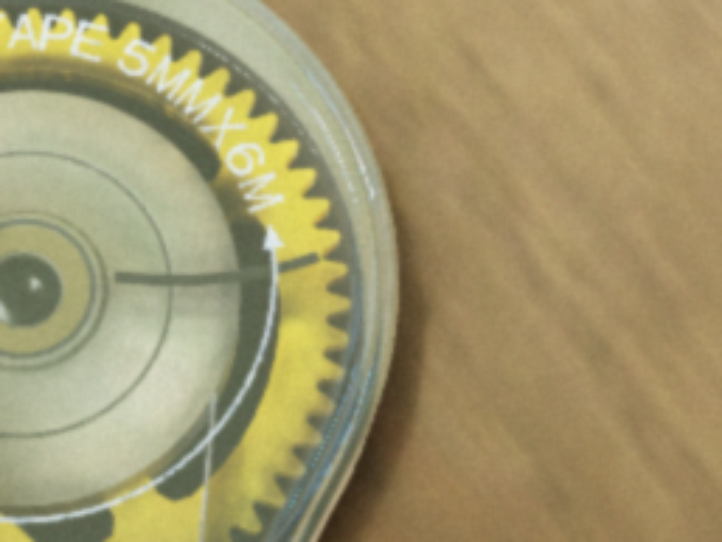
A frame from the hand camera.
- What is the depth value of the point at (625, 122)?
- It's about 148 millimeters away.
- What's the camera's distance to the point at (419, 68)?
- That's 148 millimeters.
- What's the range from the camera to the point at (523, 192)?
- Roughly 146 millimeters.
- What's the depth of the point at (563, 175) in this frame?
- Close to 147 millimeters.
